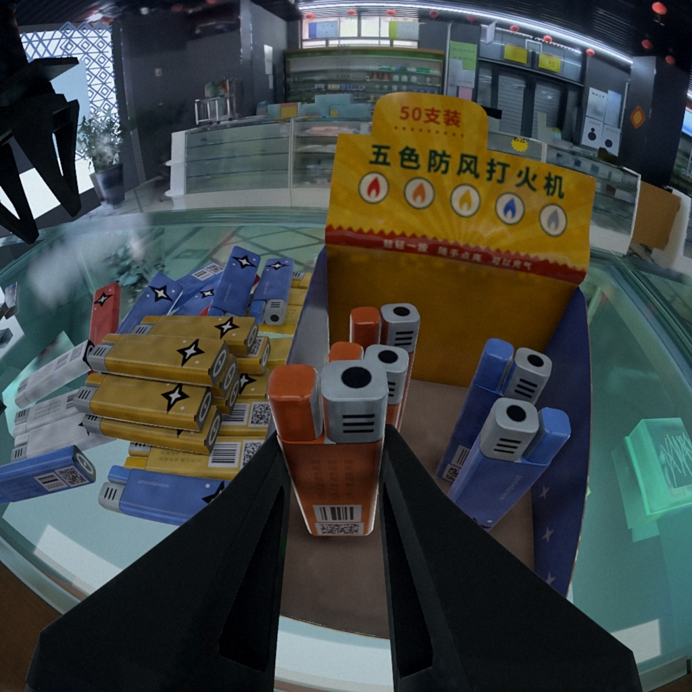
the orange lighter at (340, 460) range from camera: 8 centimeters
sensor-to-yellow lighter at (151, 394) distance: 15 centimeters
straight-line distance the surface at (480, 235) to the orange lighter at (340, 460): 12 centimeters
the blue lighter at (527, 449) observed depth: 9 centimeters
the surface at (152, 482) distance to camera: 14 centimeters
